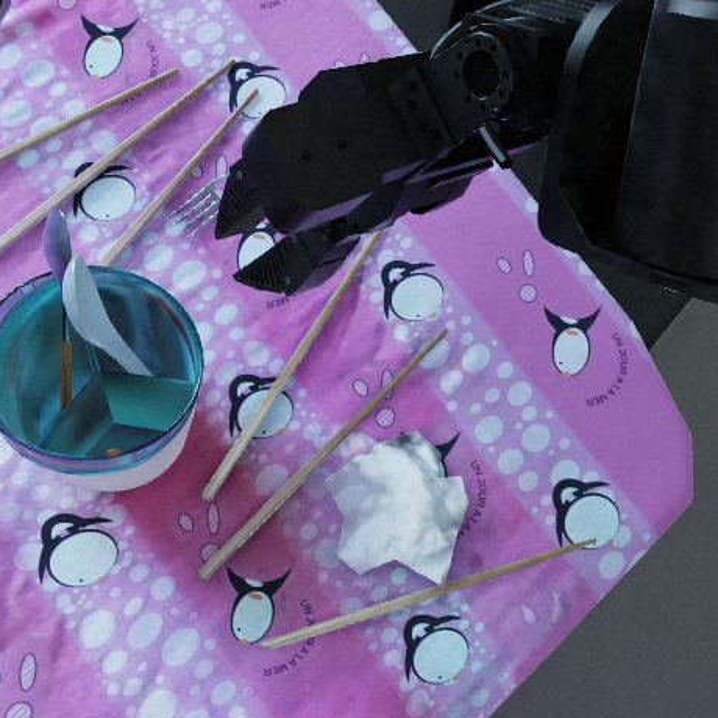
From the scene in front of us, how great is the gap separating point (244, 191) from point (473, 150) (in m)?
0.165

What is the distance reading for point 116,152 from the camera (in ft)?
2.808

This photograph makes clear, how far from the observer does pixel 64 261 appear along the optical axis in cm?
67.1

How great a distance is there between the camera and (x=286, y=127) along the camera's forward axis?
499 mm

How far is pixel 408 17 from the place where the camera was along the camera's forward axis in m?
1.197

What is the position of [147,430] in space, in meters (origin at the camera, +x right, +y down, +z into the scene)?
(-0.140, 0.047, 0.784)

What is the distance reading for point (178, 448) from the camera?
0.738 m

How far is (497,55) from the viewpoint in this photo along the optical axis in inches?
19.17

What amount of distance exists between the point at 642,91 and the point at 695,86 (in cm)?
3.1

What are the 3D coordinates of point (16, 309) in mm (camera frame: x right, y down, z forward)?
(-200, -29, 693)

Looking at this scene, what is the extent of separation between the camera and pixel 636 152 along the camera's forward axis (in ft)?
1.570

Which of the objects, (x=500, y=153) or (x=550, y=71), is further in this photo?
(x=500, y=153)

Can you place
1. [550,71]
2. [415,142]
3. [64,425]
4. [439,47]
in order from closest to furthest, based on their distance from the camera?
1. [550,71]
2. [415,142]
3. [439,47]
4. [64,425]

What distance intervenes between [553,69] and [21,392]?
0.407 meters

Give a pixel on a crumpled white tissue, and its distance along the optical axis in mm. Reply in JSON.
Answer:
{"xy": [383, 489], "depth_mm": 777}

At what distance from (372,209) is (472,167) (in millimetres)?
54

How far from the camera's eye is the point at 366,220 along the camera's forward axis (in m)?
0.587

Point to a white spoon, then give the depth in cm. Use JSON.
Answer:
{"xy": [95, 323], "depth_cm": 71.2}

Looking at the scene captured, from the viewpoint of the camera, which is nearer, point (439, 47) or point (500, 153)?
point (500, 153)
